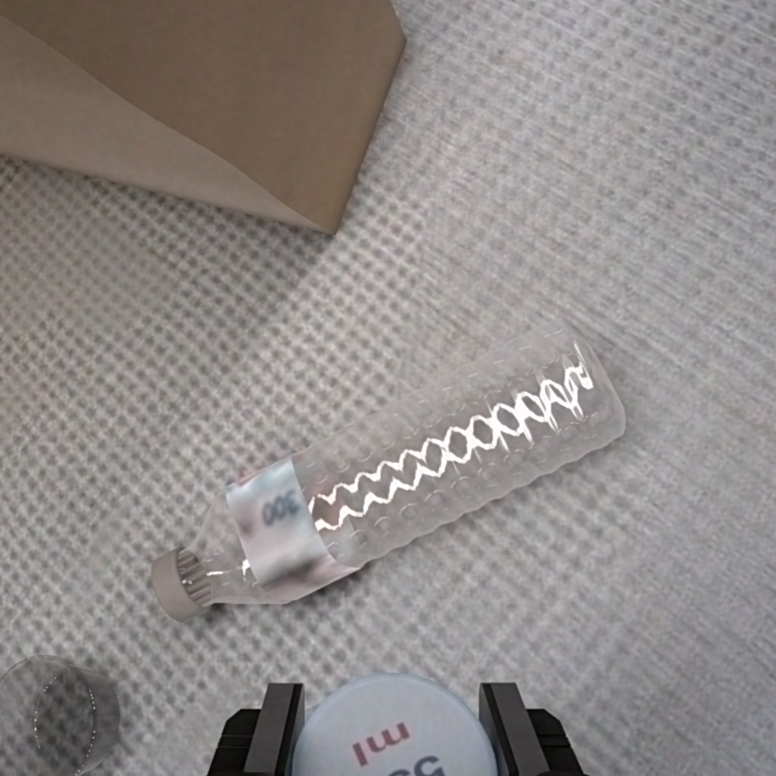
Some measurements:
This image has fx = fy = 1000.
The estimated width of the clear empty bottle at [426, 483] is 0.054 m.
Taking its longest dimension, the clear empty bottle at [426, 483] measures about 0.193 m.
